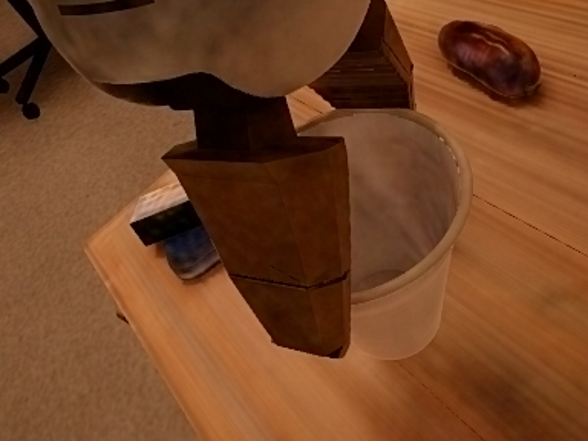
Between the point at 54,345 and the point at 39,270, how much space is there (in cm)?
25.7

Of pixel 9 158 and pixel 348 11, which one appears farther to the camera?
pixel 9 158

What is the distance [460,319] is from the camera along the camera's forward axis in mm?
350

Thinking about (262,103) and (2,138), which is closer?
(262,103)

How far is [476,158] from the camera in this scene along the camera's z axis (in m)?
0.424

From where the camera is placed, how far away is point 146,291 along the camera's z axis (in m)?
0.467

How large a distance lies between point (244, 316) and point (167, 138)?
41.44 inches

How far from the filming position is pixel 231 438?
1.169 ft

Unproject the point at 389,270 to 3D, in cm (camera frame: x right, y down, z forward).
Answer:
(6.3, 3.3, 31.6)

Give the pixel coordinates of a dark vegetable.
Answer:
[513,75]

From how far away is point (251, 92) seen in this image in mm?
109

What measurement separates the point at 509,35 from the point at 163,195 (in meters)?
0.361

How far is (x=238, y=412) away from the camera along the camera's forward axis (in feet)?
1.201

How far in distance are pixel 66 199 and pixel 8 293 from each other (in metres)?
0.301

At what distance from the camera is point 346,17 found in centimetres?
11.8

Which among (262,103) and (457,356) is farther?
(457,356)

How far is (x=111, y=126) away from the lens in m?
1.505

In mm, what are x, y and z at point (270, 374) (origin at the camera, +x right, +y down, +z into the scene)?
(-19, 122, 375)
